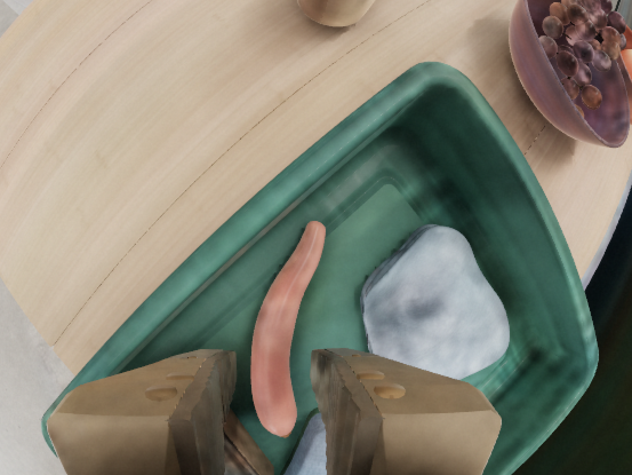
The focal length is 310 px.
- Quick one: depth of the pale cloth at (409,300)? Use centimetres.
= 19.8
- Quick one: depth of the point at (15,55)? Use centimetres.
= 15.2
- Quick one: depth of the point at (117,334)? Use centimetres.
= 11.3
- Quick one: depth of the dark red grapes at (575,88)? Use centimetres.
= 18.5
- Quick one: depth of the curved pinkish food at (268,385)? Use centimetres.
= 16.7
- Quick one: depth of the point at (432,286)? Use centimetres.
= 19.3
